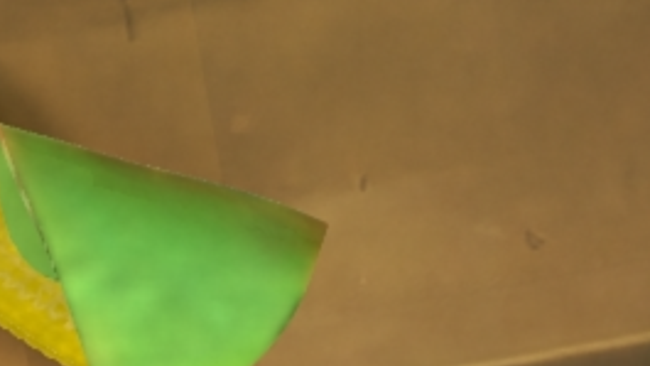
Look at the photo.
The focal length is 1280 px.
The point at <378, 151> and the point at <288, 278>: which is further from the camera? Tell me briefly.
The point at <378, 151> is the farther one.
distance from camera to the point at <634, 219>? Tell me briefly.
Roughly 332 mm.
is the point at <582, 340> further away than 400 mm from cam
Nope.
Report the point-to-point distance between the point at <288, 278> and the point at <643, 276>. Tell me briefly.
Somewhere around 187 mm.
Distance of the point at <582, 340> relative to the point at <634, 219>? Tell me briefly.
Straight line: 33 mm.
Depth of the point at <643, 276> from the viewer? Tell me briefly.
Around 334 mm.
Tell me the distance from the camera to the point at <619, 308>. Tell me briefly.
It's 335 mm away.
